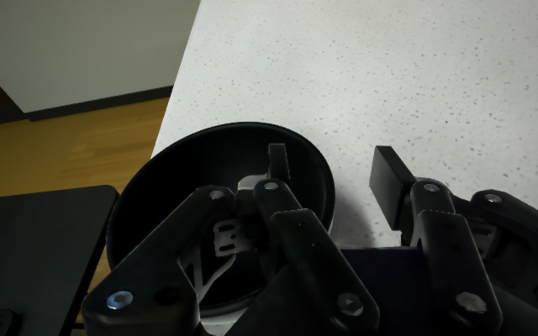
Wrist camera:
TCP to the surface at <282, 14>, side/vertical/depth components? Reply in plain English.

To get to the surface at <282, 14>: 0.006 m left, 0.040 m up and 0.336 m forward.

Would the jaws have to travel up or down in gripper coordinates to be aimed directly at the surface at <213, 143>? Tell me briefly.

It's down in the gripper's frame.

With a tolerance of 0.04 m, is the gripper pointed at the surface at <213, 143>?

No.

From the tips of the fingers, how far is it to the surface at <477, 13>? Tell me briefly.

My estimate: 0.300 m.

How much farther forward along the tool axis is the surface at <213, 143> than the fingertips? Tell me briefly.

Approximately 0.065 m.

